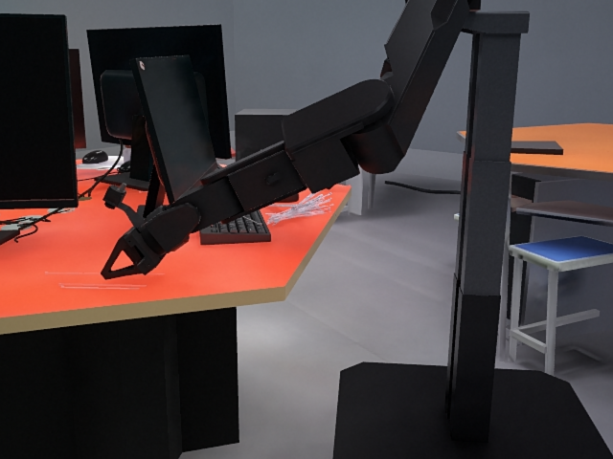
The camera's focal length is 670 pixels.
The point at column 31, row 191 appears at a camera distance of 1.177 m.
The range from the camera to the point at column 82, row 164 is 2.103 m.
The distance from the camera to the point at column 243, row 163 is 0.998 m.
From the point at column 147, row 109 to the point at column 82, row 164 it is 1.003 m.
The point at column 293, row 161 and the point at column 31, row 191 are 0.521 m apart.
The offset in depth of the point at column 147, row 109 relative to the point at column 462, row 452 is -0.282 m.
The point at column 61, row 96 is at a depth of 1.149 m.
